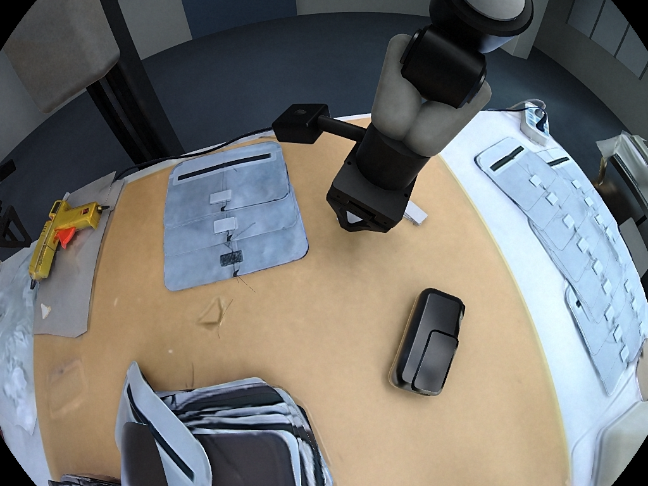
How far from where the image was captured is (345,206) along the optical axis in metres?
0.233

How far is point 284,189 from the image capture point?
1.140 ft

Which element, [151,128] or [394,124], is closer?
[394,124]

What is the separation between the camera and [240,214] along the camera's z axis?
0.330m

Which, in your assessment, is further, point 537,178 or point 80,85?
point 537,178

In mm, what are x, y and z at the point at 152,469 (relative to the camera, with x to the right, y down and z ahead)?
(-159, 210, 135)

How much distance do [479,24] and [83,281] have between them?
21.36 inches

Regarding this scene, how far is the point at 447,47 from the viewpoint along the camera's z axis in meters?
0.121

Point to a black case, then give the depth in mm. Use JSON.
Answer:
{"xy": [428, 365], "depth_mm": 214}

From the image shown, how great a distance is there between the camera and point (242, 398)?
0.672 ft

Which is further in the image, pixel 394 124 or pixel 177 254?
pixel 177 254

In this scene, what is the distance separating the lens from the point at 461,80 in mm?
129

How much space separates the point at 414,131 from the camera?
0.164 meters

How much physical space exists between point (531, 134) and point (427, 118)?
20.08 inches

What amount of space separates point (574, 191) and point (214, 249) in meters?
0.683

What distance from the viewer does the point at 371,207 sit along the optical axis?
0.205 meters

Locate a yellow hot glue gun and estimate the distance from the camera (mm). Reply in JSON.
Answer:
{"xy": [49, 237], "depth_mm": 287}

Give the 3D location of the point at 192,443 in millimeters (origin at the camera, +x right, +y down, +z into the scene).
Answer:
(-97, 148, 133)

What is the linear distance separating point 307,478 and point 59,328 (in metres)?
0.426
